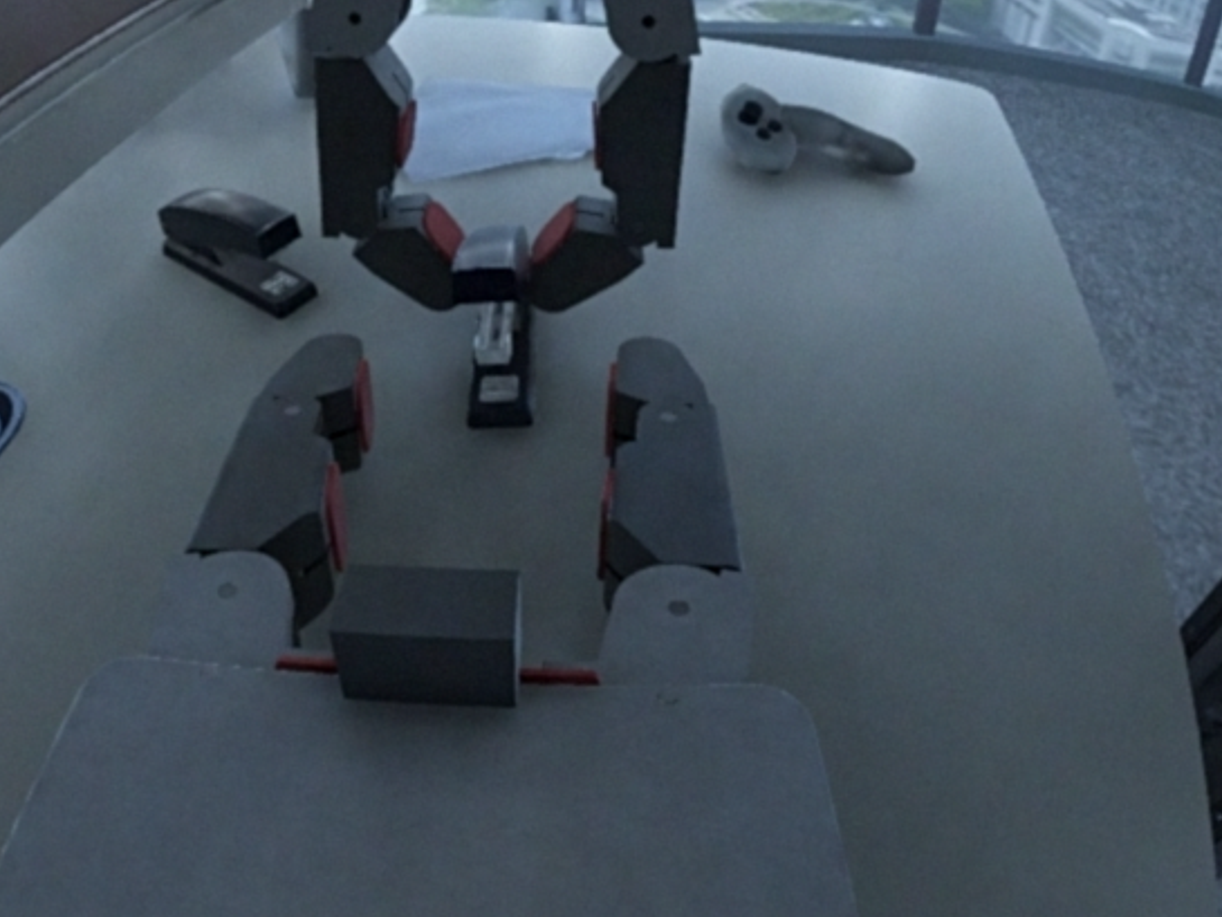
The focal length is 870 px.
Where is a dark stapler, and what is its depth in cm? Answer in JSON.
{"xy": [489, 252], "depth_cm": 37.5}
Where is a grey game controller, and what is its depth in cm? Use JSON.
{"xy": [783, 128], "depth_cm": 59.2}
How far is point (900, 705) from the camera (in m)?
0.294
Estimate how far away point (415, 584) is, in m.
0.191
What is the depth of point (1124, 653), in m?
0.301
